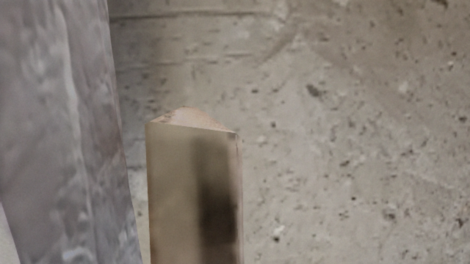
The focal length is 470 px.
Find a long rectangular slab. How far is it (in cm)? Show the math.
Position in the image: (186, 224)
Opposite edges: (147, 185), (242, 184)
Span in pixels = sqrt((242 - 147)**2 + (185 - 184)**2) = 95 px
Real span ~ 1.1 cm
Depth = focal length * real span / span in pixels = 470 * 1.1 / 95 = 5.4 cm
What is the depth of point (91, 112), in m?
0.207
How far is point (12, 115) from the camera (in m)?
0.150
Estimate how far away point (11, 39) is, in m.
0.148
